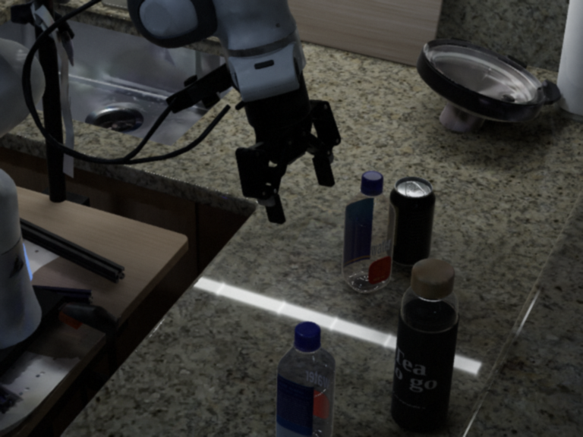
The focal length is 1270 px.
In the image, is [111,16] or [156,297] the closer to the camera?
[156,297]

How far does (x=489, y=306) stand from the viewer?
1790mm

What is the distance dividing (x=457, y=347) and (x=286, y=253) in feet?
1.027

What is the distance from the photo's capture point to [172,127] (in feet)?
8.258

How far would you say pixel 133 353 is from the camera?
5.562ft

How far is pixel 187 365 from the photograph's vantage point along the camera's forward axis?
1676 mm

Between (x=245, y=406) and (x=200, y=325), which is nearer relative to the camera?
(x=245, y=406)

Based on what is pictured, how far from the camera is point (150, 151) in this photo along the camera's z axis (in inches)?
83.26

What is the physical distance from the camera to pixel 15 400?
65.92 inches

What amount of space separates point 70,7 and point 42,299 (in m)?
0.947

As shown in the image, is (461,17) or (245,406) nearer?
(245,406)

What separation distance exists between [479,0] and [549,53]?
0.538 feet

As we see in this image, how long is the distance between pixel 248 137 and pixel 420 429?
74.6 cm

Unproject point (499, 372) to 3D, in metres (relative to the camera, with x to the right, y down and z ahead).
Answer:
(0.246, 0.182, 1.500)

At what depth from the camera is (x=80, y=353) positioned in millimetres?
1761

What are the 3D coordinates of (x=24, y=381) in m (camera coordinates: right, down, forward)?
(-0.359, 0.219, 1.708)

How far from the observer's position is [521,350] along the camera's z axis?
153.5 centimetres

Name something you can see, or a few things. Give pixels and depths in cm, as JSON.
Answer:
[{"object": "clear water bottle", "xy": [367, 228], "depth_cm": 173.6}, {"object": "dark bottle", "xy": [413, 412], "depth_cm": 155.7}]
